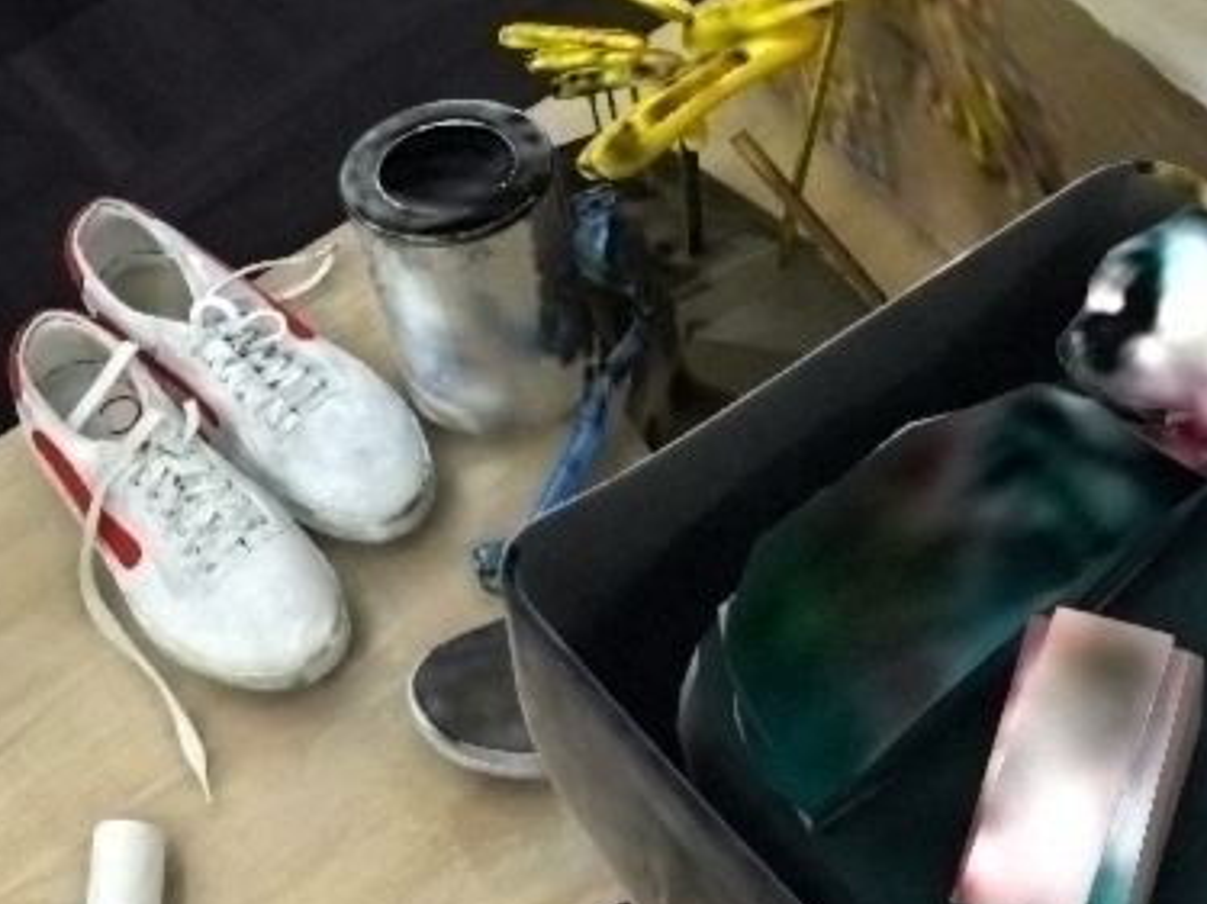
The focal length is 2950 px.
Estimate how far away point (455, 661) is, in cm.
136.5
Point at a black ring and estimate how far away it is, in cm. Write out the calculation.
Pixel: (413, 197)
Opposite edges: (341, 173), (556, 173)
Apparent size = 556 − 341 = 215 px
Actual size ≈ 10.2 cm
Distance = focal length × actual size ÷ apparent size = 2950 × 10.2 ÷ 215 = 140.0 cm
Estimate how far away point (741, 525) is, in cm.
117.8
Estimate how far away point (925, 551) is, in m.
1.066
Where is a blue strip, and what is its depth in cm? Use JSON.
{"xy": [593, 387], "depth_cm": 144.5}
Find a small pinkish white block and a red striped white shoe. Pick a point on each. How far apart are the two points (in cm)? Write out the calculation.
Small pinkish white block: at (1076, 767), depth ≈ 97.8 cm
Red striped white shoe: at (185, 567), depth ≈ 140.7 cm
Offset across the image ≈ 39.0 cm
Depth offset = 140.7 − 97.8 = 42.9 cm
Distance = √(offset across the image² + depth offset²) = √(39.0² + 42.9²) = 58.0 cm
